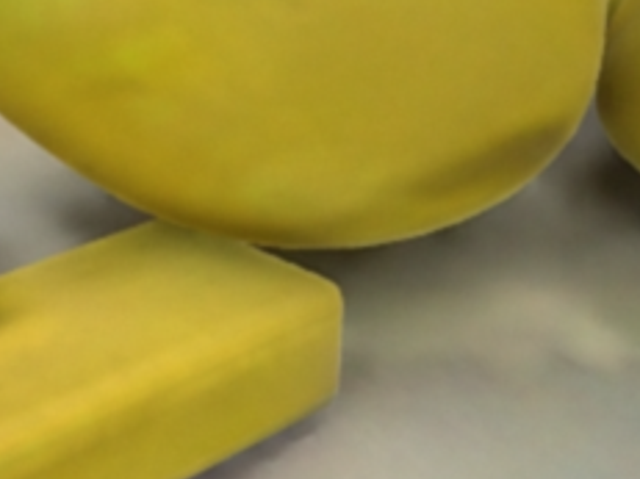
The camera's distance to the spot at pixel (26, 114) comes out to 17.3 centimeters.
The camera's distance to the spot at pixel (236, 197) comes out to 17.1 centimeters.
The camera's distance to the spot at pixel (234, 402) comes out to 16.1 centimeters.
